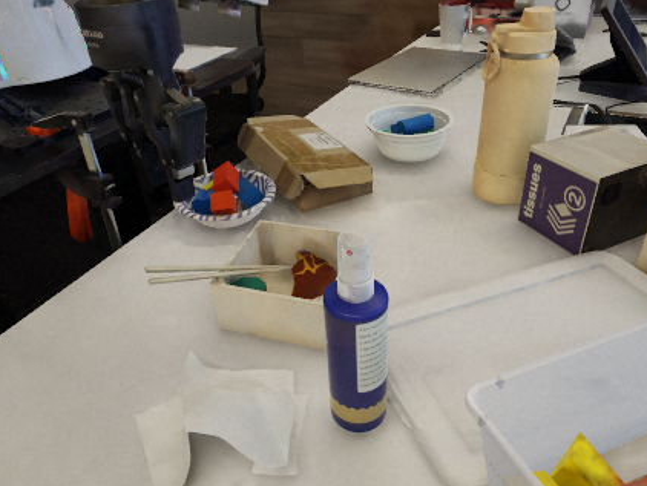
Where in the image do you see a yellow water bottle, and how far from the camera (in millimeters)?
[529, 115], 674 millimeters

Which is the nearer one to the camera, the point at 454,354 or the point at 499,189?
the point at 454,354

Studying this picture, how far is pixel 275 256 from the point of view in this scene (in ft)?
2.158

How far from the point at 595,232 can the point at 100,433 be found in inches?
22.95

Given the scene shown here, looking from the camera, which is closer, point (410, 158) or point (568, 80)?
point (410, 158)

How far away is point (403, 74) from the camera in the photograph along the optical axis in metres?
1.259

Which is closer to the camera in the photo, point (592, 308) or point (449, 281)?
point (592, 308)

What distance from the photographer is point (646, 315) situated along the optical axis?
54.1 cm

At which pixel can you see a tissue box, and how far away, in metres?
(563, 206), 0.633 metres

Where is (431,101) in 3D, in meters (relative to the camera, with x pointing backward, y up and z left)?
(-1.137, 0.314, -0.240)

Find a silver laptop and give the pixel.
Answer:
(408, 69)

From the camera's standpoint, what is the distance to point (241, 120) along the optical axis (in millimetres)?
1860

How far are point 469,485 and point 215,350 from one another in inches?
11.01

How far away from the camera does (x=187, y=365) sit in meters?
0.468

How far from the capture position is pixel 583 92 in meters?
1.127

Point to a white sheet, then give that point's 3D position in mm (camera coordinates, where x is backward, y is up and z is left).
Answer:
(255,403), at (-442, -138, 59)

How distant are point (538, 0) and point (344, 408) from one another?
4.910 ft

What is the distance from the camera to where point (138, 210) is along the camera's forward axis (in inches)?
35.05

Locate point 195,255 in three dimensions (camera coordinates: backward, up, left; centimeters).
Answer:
(-69.3, -1.6, 17.4)

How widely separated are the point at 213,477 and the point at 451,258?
1.259ft

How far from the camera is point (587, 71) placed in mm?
1127

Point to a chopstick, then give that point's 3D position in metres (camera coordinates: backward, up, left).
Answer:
[154,281], at (-0.481, -0.036, 0.160)
